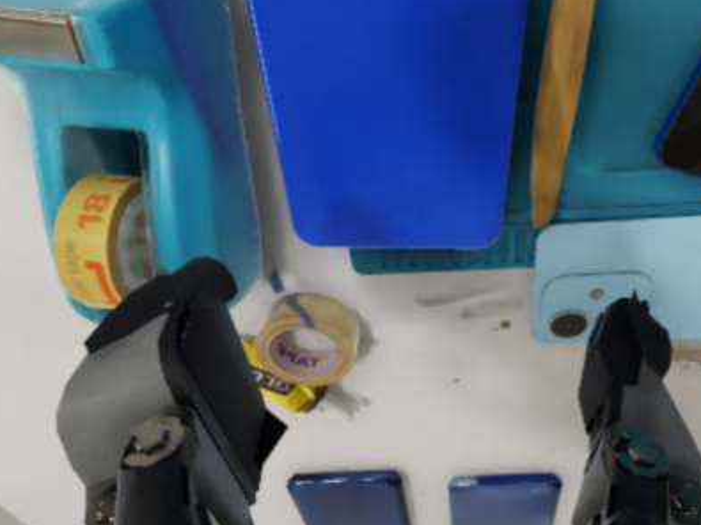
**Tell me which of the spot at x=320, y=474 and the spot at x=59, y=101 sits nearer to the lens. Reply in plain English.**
The spot at x=320, y=474 and the spot at x=59, y=101 differ in depth, and the closer of them is the spot at x=59, y=101.

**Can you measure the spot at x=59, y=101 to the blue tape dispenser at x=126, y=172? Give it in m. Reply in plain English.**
Between the spot at x=59, y=101 and the blue tape dispenser at x=126, y=172, the distance is 0.038 metres.

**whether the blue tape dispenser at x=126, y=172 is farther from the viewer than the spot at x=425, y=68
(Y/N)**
Y

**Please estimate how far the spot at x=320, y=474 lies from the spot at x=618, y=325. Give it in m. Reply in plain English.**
Taking depth into account, the spot at x=320, y=474 and the spot at x=618, y=325 are 0.253 metres apart.

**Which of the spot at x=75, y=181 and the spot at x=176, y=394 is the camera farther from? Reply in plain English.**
Comparing how far the spot at x=75, y=181 and the spot at x=176, y=394 are from the camera, the farther is the spot at x=75, y=181.

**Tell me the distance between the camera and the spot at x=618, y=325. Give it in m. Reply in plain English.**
The range from the camera to the spot at x=618, y=325 is 0.101 metres.

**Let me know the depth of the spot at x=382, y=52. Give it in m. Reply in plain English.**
Looking through the camera, the spot at x=382, y=52 is about 0.133 metres away.

